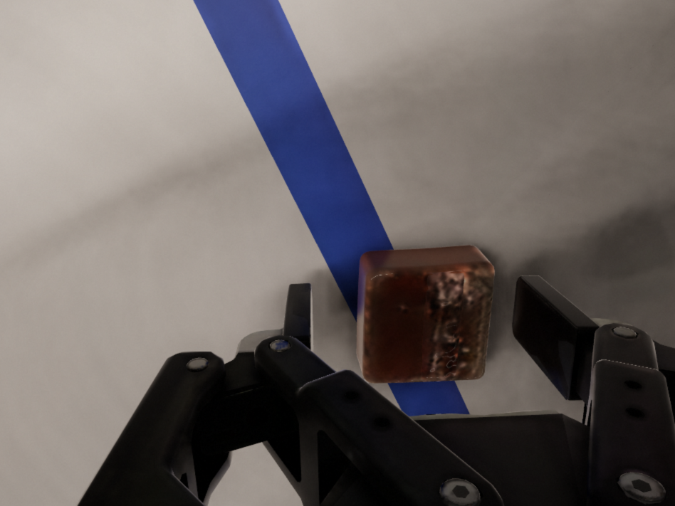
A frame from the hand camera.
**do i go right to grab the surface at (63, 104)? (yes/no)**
no

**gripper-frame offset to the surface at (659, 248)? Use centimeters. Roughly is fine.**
You'd move 9 cm to the right, 1 cm up and 1 cm forward.

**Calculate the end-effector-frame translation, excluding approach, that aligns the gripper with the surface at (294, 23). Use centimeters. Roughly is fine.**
The move is 4 cm to the left and 9 cm up.

